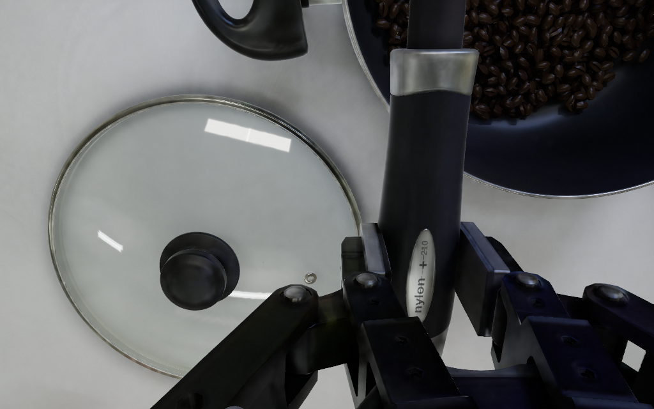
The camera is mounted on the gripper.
**Question:** For alignment with the coffee beans @ (x=584, y=47), how should the TCP move sideways and vertically in the tool frame?
[A] right: 14.4 centimetres, then up: 5.5 centimetres [B] left: 14.4 centimetres, then down: 5.5 centimetres [C] left: 14.4 centimetres, then up: 5.5 centimetres [D] right: 14.4 centimetres, then down: 5.5 centimetres
**Answer:** A

**Question:** what's the forward distance to the coffee beans @ (x=584, y=47) from the fingertips along the gripper's axis
[A] 9.7 centimetres [B] 34.5 centimetres [C] 18.3 centimetres
**Answer:** C

